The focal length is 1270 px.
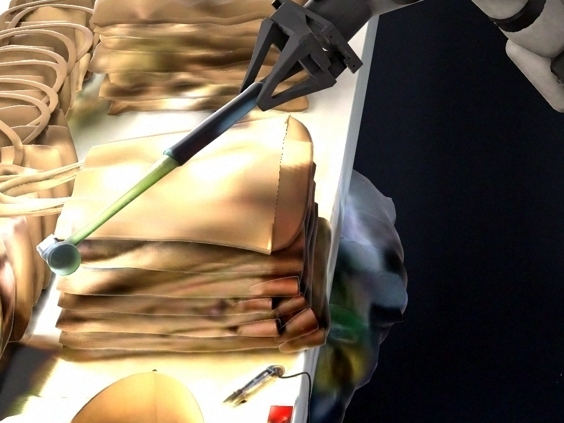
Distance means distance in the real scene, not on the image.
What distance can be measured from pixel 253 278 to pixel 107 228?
8.78 inches

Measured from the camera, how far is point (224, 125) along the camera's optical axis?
1.236 m

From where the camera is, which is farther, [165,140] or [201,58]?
[201,58]

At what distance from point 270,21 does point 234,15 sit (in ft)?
4.097

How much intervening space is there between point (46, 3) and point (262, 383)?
4.301 ft

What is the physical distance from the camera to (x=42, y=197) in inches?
83.43

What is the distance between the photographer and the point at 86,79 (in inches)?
109.92

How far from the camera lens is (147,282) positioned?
1.852 metres

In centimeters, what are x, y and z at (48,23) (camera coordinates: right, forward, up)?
(-49.7, 269.8, 40.0)

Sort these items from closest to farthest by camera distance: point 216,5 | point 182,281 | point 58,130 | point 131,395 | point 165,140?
point 131,395 < point 182,281 < point 165,140 < point 58,130 < point 216,5

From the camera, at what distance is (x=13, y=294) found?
1.934m

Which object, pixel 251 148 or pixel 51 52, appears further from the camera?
pixel 51 52

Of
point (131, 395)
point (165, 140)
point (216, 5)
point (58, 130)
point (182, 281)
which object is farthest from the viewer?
point (216, 5)

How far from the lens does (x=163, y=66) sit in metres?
2.531

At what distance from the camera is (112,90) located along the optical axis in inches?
102.76

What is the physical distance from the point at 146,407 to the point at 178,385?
0.056 meters

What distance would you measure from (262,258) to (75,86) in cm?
99.9

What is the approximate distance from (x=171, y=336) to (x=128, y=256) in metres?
0.145

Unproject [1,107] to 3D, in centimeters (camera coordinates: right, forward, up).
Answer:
(-53.0, 239.6, 19.7)

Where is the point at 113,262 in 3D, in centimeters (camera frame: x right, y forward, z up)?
(-24.5, 183.9, -7.4)

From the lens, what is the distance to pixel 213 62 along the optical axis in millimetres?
2543

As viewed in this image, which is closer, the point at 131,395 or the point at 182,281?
the point at 131,395

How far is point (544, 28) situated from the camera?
1368 mm
